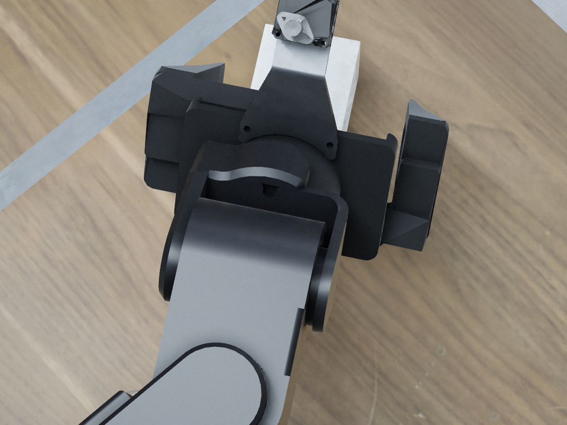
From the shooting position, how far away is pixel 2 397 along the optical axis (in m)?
0.979

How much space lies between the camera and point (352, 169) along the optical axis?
0.862 meters

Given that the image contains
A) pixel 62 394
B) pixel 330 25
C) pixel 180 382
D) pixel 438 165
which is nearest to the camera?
pixel 180 382

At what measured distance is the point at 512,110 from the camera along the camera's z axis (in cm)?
102.5

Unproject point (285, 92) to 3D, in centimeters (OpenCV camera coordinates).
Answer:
(0.1, -5.6, 84.4)

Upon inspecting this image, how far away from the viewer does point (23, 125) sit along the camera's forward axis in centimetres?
102.7

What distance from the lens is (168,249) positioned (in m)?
0.789

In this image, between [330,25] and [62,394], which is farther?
[62,394]

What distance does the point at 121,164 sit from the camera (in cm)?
101.9

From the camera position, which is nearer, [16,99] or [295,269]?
[295,269]

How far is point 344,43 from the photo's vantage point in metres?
0.983

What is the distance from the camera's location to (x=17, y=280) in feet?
3.278

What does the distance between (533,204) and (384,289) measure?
0.097 meters

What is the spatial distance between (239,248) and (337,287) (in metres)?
0.224

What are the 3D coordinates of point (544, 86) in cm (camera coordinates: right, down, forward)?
(14.8, -7.1, 103.0)

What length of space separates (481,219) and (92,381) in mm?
232

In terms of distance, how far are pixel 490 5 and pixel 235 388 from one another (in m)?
0.375

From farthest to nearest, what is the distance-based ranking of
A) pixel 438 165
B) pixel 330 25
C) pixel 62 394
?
pixel 62 394
pixel 438 165
pixel 330 25

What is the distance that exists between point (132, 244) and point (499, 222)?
0.204 meters

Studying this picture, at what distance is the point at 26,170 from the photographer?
1.019 meters

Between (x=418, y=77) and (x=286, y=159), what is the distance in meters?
0.228

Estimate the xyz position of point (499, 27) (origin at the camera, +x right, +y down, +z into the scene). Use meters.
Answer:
(0.124, -0.106, 1.041)

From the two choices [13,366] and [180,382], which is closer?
[180,382]
